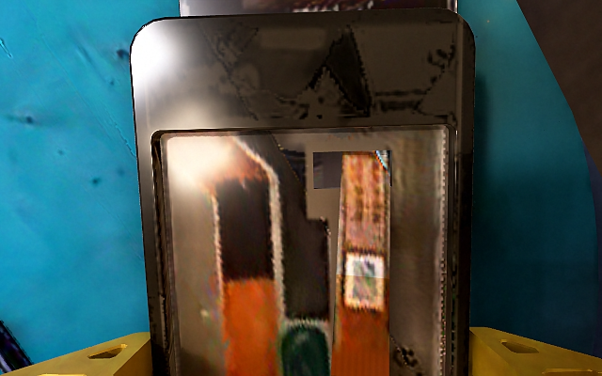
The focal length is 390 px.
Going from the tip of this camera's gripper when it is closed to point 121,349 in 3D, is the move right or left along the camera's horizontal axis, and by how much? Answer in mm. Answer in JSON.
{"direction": "left", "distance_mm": 40}

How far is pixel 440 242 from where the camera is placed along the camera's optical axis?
0.280ft

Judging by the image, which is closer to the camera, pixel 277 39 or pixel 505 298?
pixel 277 39

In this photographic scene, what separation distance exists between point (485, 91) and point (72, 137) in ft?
0.380

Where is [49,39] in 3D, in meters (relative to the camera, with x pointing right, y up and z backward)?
(-0.070, 0.041, -0.107)

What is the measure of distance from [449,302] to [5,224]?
12.4 cm

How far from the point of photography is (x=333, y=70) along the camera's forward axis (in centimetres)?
7.8

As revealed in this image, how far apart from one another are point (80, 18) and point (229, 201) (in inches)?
2.75

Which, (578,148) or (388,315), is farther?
(578,148)

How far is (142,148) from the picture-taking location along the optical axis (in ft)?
0.263

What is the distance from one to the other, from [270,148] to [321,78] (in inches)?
0.71

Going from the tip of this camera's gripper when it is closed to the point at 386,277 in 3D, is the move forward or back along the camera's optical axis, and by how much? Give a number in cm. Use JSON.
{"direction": "back", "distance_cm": 1.7}

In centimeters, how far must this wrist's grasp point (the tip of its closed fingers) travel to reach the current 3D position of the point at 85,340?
7.2

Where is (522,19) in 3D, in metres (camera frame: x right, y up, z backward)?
(0.059, 0.045, -0.103)

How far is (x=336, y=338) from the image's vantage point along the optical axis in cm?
7.2

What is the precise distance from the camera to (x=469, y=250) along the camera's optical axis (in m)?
0.082

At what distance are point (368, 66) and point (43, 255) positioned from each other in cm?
10.6

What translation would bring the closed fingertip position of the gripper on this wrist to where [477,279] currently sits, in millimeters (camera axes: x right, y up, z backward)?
(49, 11, -19)

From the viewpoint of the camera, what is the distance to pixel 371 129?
3.26 inches

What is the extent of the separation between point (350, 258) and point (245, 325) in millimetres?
31

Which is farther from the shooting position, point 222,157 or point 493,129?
point 493,129

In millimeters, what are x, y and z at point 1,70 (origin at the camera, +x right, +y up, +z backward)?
(-84, 33, -108)

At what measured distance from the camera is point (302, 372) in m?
0.089

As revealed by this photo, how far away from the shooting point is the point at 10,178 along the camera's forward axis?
0.112 meters

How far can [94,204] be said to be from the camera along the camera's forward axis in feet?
0.368
